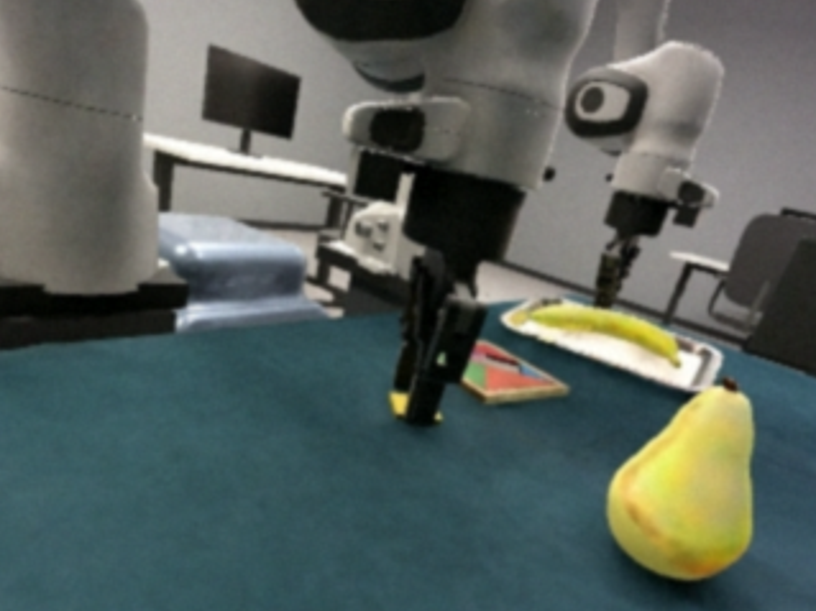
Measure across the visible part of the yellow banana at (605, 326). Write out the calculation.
Real span ≈ 17.2 cm
Edges: (543, 306), (677, 349)
Apparent span = √((677 − 543)² + (349 − 306)²) = 141 px
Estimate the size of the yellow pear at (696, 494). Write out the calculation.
Real span ≈ 8.3 cm
Edges: (632, 557), (751, 442)
Apparent span = √((751 − 632)² + (557 − 442)²) = 165 px
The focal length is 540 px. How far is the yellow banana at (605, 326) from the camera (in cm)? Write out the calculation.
Distance = focal length × real span ÷ apparent span = 540 × 17.2 ÷ 141 = 65.9 cm
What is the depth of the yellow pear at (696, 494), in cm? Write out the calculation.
Distance = focal length × real span ÷ apparent span = 540 × 8.3 ÷ 165 = 27.2 cm
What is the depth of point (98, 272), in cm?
44.1
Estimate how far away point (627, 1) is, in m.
0.75
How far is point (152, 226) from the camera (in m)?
0.50
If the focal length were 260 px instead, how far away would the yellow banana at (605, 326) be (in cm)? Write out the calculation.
Distance = focal length × real span ÷ apparent span = 260 × 17.2 ÷ 141 = 31.7 cm
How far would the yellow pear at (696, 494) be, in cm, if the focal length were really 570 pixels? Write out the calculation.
Distance = focal length × real span ÷ apparent span = 570 × 8.3 ÷ 165 = 28.7 cm
